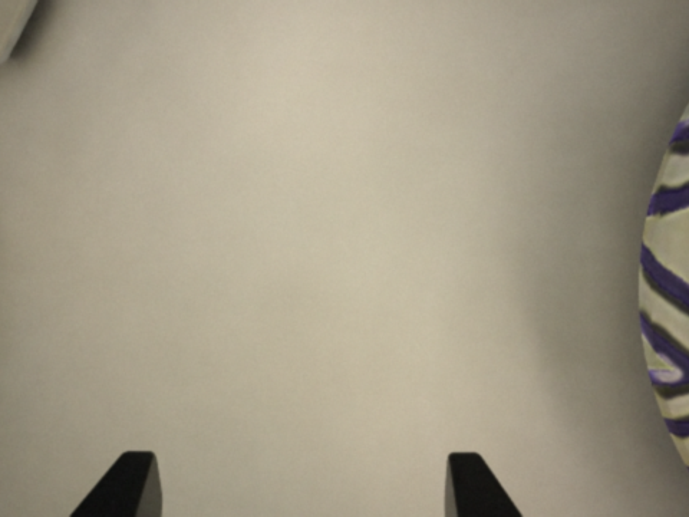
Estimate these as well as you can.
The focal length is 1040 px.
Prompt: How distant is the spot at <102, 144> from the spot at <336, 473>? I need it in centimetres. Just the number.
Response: 10.2

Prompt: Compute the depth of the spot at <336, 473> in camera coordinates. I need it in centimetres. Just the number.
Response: 26.4

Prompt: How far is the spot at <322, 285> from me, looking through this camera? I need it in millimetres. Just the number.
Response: 251

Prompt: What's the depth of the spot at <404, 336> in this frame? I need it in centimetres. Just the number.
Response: 24.8

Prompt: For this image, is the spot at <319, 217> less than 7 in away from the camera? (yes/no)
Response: no

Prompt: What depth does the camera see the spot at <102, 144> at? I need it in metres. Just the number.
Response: 0.258

